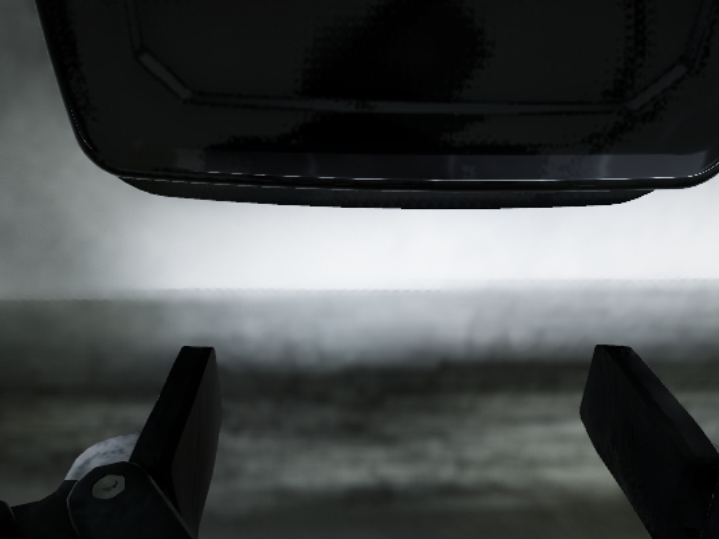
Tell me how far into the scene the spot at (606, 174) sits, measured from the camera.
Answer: 15.2 cm
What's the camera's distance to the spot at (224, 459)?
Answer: 24.8 cm
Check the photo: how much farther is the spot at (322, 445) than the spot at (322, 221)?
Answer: 4.1 cm
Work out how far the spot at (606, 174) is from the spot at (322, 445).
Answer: 16.6 cm
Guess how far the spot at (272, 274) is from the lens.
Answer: 21.8 cm
